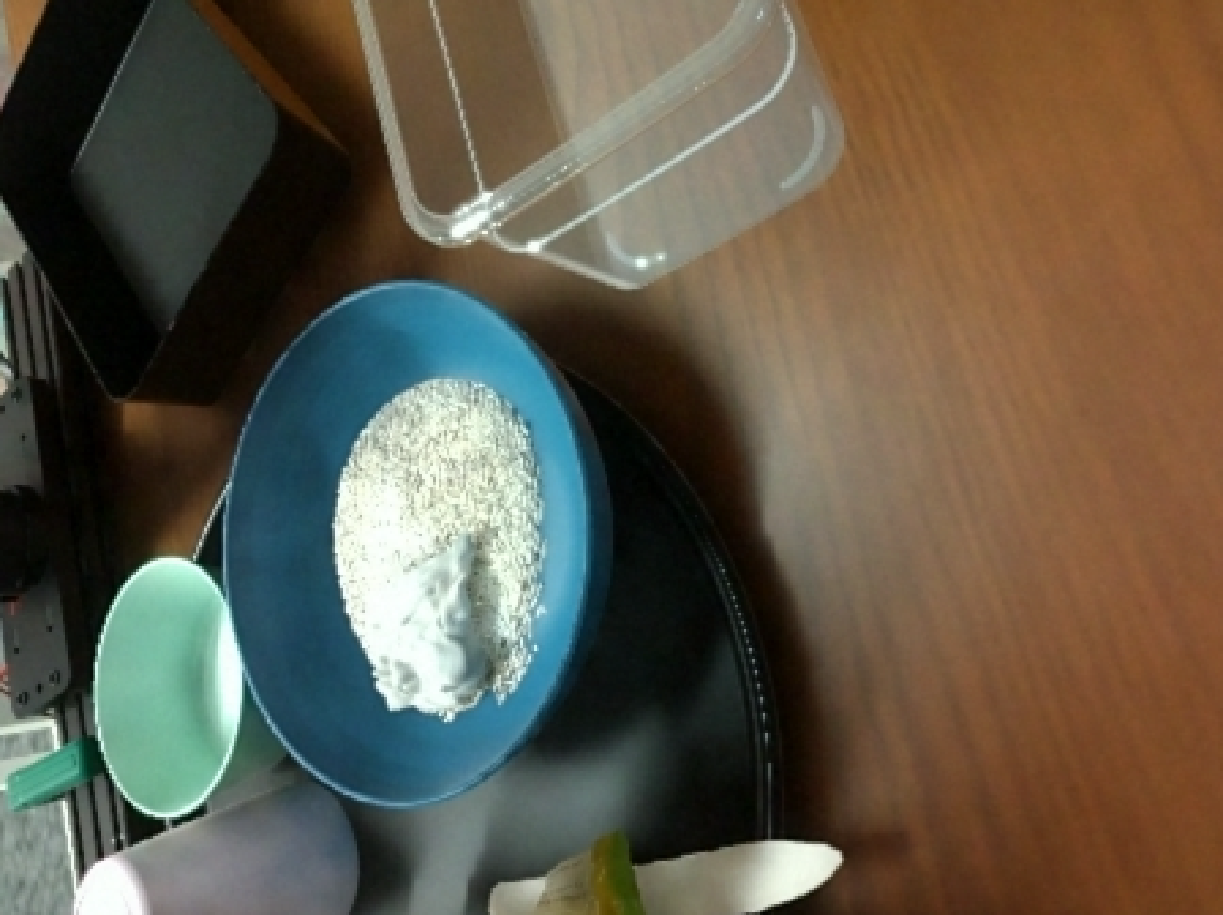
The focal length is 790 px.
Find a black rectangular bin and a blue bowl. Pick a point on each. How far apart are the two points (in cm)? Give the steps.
Black rectangular bin: at (192, 153), depth ≈ 47.8 cm
Blue bowl: at (287, 673), depth ≈ 34.7 cm
Gap in the image plane ≈ 31.4 cm
Depth gap = 47.8 − 34.7 = 13.1 cm
Total distance = √(gap in the image plane² + depth gap²) = √(31.4² + 13.1²) = 34.0 cm
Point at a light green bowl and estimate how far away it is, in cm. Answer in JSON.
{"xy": [197, 728], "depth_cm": 41.7}
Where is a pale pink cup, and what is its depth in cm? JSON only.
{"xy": [129, 908], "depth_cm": 30.1}
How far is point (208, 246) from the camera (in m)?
0.462
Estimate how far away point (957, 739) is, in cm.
25.7
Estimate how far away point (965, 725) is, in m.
0.256
